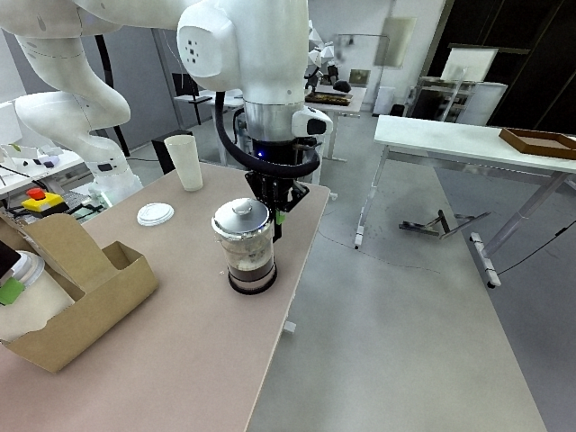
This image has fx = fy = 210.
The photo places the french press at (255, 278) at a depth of 15.5in.
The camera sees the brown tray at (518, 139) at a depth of 42.6in.
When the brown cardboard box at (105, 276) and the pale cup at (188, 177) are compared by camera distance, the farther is the pale cup.
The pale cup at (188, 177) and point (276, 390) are 41.3in apart.
